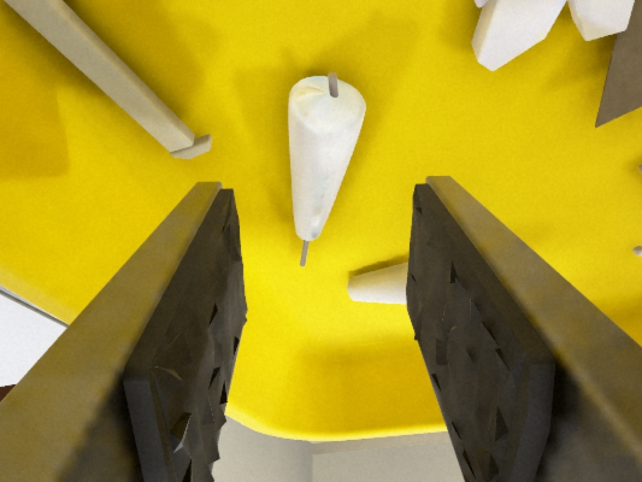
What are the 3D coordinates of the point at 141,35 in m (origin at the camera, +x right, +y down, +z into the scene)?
(-0.036, -0.041, 0.094)

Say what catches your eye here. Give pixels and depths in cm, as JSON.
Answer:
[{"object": "foam strip", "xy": [133, 90], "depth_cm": 9.9}]

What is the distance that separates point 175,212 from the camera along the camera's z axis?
0.062m

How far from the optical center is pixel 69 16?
3.46 inches

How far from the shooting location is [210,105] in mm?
108

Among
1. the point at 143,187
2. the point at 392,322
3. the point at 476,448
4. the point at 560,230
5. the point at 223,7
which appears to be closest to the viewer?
the point at 476,448

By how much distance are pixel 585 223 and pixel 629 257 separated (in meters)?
0.030

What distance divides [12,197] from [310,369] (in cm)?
14.5

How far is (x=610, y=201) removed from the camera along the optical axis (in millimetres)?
137

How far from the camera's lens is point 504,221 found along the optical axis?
0.143m

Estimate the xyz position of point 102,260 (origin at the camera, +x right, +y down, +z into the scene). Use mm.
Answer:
(-53, 5, 114)

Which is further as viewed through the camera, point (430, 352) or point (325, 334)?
point (325, 334)

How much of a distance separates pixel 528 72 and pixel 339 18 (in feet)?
0.143

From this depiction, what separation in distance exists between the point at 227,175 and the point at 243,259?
3.9cm

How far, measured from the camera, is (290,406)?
202 millimetres

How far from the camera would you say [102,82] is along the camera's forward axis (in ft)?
0.320

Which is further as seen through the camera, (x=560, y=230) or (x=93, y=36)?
(x=560, y=230)

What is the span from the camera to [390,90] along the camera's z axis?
0.345ft
